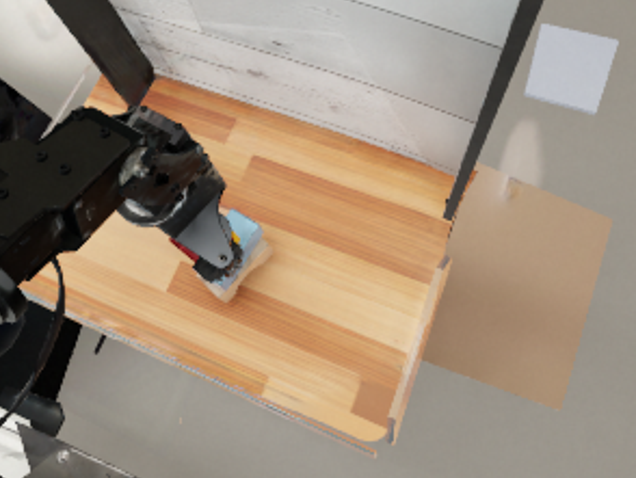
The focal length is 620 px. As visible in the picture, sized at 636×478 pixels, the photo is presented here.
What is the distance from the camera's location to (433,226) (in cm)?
57.2

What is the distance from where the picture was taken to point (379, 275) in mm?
565

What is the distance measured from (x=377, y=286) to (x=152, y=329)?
0.670 feet

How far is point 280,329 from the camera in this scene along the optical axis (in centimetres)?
56.2

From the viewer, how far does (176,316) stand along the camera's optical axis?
22.51 inches

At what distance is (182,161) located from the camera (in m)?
0.307

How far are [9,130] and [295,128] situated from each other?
0.403 m

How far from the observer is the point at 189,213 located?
36.9cm

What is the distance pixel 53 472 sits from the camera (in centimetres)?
53.3

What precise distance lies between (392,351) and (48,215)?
363 mm

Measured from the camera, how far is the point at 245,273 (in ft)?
1.815

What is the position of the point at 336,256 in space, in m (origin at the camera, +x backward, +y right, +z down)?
(-0.573, 0.016, 0.013)

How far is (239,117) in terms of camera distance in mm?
614

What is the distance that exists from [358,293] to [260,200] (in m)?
0.126

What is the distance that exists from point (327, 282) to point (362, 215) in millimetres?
69

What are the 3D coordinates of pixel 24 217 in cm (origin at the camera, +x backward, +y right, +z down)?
(-23.5, -11.2, -0.9)

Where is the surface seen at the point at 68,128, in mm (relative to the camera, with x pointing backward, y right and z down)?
(-259, -107, -47)

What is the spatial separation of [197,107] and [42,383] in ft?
2.125

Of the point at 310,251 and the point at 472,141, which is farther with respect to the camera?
the point at 310,251
